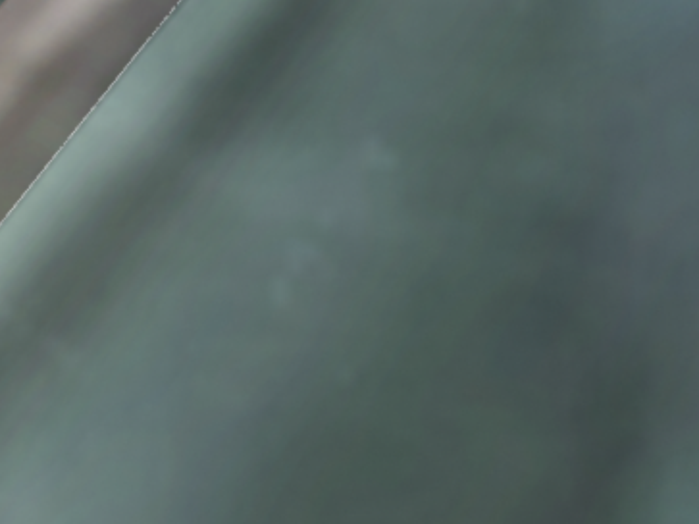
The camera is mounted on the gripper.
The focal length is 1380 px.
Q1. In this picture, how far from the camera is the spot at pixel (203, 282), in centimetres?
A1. 23 cm

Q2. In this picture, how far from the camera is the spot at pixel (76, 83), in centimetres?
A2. 25 cm

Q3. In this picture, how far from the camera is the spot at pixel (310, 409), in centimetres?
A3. 22 cm

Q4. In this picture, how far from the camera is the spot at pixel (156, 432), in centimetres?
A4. 22 cm

